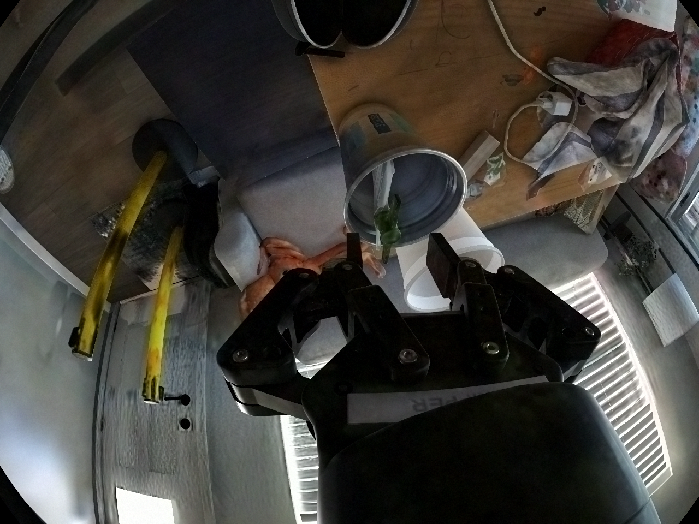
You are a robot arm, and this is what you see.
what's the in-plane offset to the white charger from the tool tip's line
Right: 23.1 centimeters and up: 12.7 centimeters
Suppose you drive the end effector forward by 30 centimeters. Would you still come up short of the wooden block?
No
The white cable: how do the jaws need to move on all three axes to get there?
Right: 20.1 centimeters, up: 11.4 centimeters and forward: 15.3 centimeters
